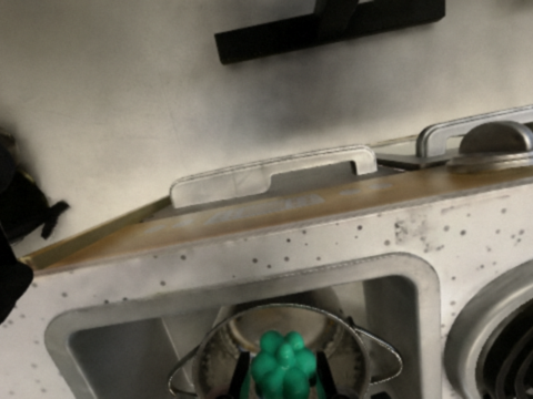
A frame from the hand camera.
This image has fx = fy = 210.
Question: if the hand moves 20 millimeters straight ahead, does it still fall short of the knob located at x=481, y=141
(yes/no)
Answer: No.

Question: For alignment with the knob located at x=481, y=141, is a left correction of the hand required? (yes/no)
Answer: No.

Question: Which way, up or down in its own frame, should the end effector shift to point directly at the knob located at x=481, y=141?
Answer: Up.

